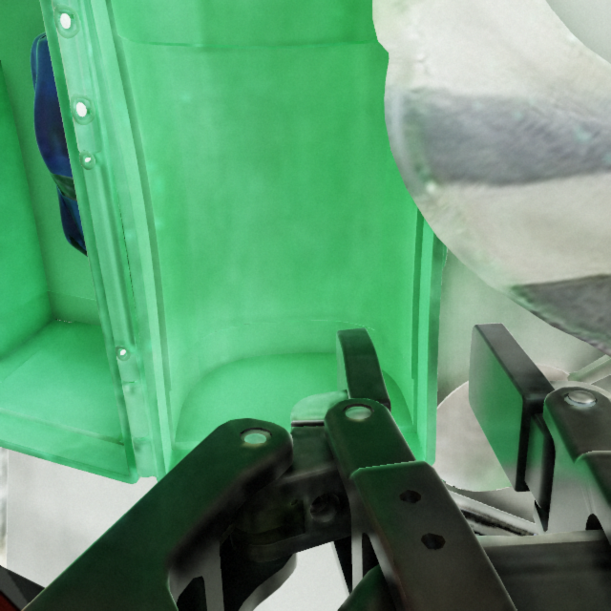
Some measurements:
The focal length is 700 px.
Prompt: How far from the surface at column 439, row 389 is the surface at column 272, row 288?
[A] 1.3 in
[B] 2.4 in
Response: [B] 2.4 in

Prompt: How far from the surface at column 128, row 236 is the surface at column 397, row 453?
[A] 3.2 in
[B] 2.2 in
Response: [A] 3.2 in

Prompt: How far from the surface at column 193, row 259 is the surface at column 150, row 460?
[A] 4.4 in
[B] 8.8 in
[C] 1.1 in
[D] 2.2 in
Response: [D] 2.2 in

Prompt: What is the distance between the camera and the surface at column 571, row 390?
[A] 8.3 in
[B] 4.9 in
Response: [B] 4.9 in

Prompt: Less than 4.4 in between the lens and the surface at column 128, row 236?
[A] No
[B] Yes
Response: [A] No

